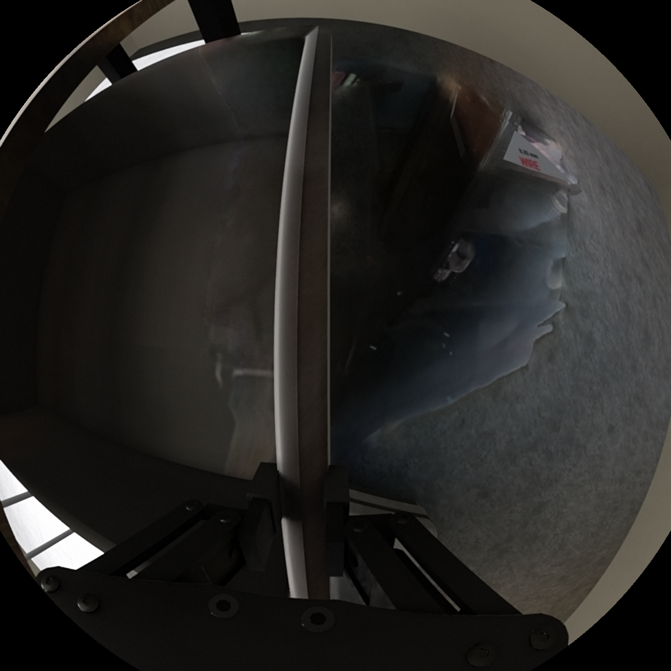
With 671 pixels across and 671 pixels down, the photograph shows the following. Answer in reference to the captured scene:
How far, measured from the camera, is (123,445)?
0.543 feet

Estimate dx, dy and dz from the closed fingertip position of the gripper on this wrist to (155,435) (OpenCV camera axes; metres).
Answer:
(-0.130, 0.029, 0.086)

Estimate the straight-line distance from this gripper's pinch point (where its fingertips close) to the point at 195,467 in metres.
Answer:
0.136

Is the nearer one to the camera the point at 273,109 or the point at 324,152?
the point at 324,152

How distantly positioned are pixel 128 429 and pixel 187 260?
0.486 feet

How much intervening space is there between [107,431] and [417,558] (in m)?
0.258

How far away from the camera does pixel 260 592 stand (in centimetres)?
7.3

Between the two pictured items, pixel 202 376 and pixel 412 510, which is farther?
pixel 412 510

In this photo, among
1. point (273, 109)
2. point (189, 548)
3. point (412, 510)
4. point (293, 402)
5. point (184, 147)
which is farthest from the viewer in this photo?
point (412, 510)

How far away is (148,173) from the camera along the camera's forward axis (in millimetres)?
185

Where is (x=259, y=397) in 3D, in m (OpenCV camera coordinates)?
(-0.050, 0.040, 0.167)

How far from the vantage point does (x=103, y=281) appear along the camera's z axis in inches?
6.98

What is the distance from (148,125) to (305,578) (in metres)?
0.329

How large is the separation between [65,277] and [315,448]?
0.323m

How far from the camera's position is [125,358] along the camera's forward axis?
0.562 ft

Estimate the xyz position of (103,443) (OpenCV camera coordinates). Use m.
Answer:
(-0.205, 0.095, 0.159)

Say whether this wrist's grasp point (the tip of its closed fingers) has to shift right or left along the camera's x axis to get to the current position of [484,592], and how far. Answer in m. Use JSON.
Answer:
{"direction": "right", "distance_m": 0.036}

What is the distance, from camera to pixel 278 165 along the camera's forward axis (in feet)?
0.592

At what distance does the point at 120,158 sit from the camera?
0.174 metres

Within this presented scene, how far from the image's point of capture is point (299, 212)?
73 millimetres

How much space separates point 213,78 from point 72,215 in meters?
0.243

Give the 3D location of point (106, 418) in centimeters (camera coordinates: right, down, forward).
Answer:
(-20.4, 7.3, 16.8)

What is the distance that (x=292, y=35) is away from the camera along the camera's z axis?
0.295 ft

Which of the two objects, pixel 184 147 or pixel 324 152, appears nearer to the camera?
pixel 324 152

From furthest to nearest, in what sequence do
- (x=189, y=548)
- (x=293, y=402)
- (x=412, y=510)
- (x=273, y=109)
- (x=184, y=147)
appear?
(x=412, y=510) → (x=184, y=147) → (x=273, y=109) → (x=293, y=402) → (x=189, y=548)

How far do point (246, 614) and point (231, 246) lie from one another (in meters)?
0.196

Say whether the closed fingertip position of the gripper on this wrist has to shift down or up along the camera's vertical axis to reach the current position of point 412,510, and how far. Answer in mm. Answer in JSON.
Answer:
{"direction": "down", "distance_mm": 631}
